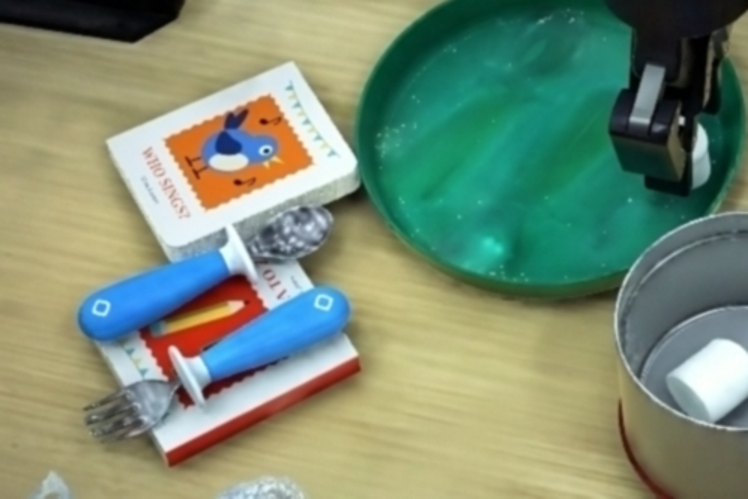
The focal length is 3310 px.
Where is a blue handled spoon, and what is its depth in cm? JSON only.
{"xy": [278, 241], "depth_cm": 153.7}
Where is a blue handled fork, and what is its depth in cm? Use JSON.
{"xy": [248, 343], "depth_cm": 149.2}
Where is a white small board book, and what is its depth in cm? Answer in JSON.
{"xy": [173, 176], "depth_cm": 156.4}
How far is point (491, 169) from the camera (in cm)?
157.3
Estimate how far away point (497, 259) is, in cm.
154.2
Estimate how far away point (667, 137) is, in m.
1.43
